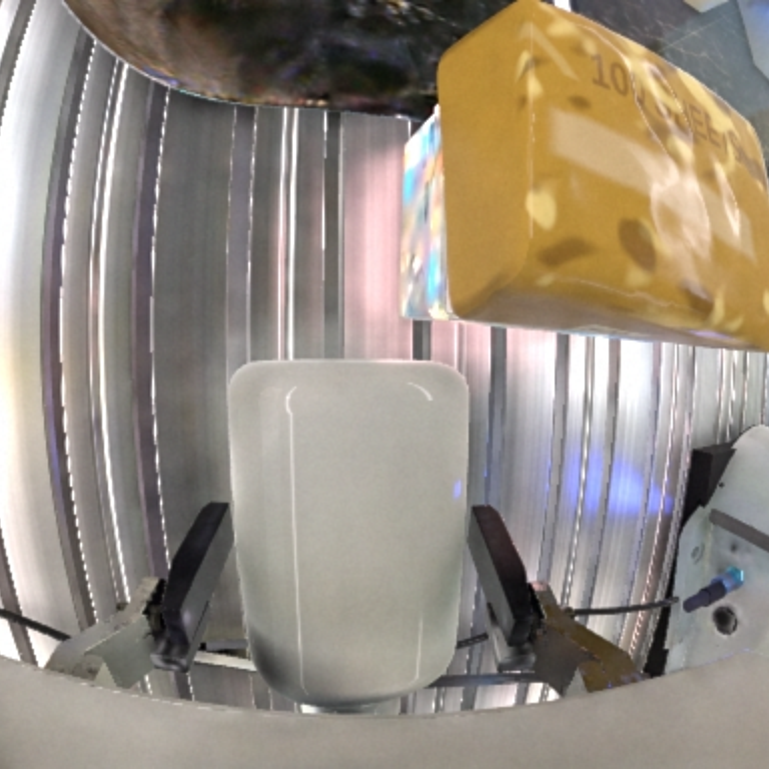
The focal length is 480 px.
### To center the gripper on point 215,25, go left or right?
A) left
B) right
A) left

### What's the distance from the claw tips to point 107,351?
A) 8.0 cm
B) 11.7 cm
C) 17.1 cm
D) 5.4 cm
B) 11.7 cm

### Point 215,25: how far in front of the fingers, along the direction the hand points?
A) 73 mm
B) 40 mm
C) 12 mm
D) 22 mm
A) 73 mm

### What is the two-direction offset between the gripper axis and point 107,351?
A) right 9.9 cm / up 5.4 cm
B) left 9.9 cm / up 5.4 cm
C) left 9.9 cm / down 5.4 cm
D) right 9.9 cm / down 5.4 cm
B) left 9.9 cm / up 5.4 cm

